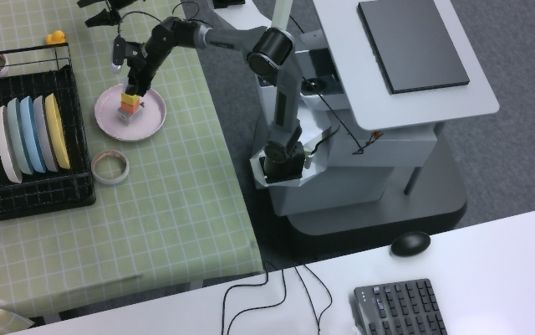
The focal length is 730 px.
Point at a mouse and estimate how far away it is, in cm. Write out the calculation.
Pixel: (420, 241)
Endpoints: (390, 251), (430, 238)
Apparent size = √((430 − 390)² + (251 − 238)²) = 42 px
Real size ≈ 10.5 cm
Depth = focal length × real size ÷ apparent size = 730 × 10.5 ÷ 42 = 182.5 cm
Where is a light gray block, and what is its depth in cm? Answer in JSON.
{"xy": [139, 110], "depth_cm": 189.9}
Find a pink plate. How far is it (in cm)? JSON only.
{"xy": [110, 105], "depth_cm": 192.7}
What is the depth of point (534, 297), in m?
1.78
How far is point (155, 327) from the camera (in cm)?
162.3
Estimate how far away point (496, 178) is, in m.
2.85
